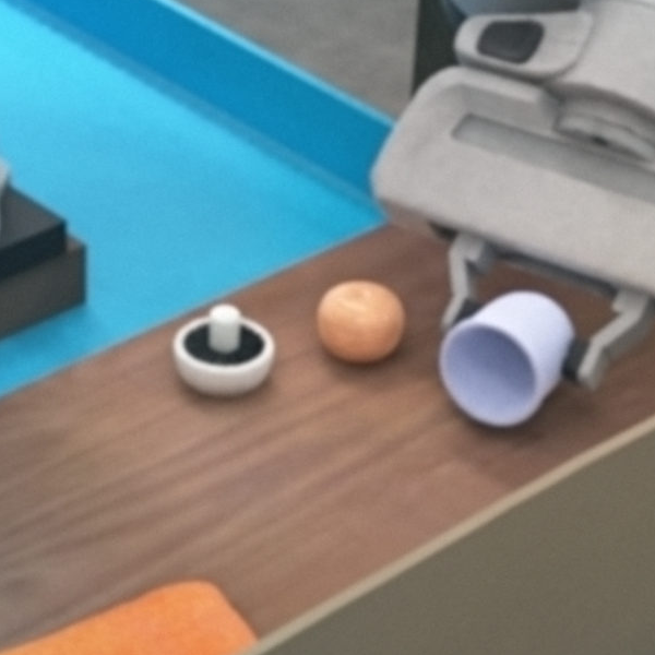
How far does the camera sit from the pale lavender cup at (524, 360)? Measure in centimetres. -> 117.0
What's the 3D distance the pale lavender cup at (524, 360) to the spot at pixel (419, 109)? Measure in centimetres. -> 12.9
Which is farther out, the spot at pixel (284, 270) or the spot at pixel (376, 650)? -> spot at pixel (284, 270)
The spot at pixel (537, 211) closer than 50 centimeters to the lens? Write 1 for yes and 0 for no. -> 0
Measure the straight-line distance from the spot at pixel (284, 270) to the light orange ball at (377, 320). Measure in centimetres. -> 9.9
need distance the spot at pixel (478, 318) to the spot at pixel (397, 551)
Measure in centimetres. -> 11.8
